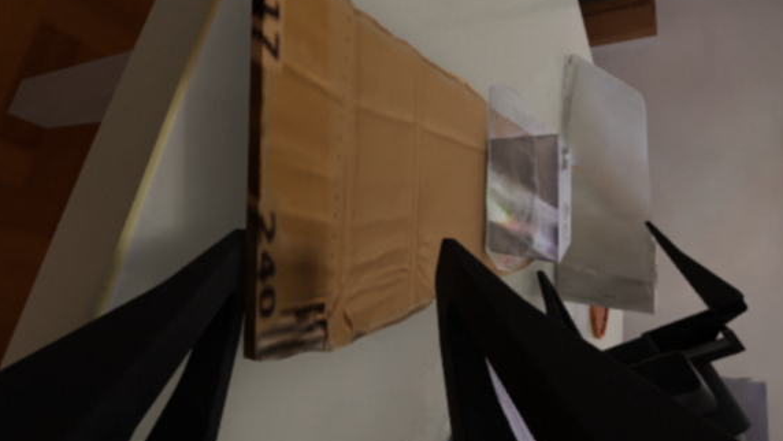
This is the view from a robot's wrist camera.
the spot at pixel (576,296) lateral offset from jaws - right: 23.1 centimeters
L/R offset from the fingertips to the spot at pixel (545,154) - right: 11.1 centimeters
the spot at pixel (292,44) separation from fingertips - 5.5 centimeters
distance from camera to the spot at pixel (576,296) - 47.4 centimeters
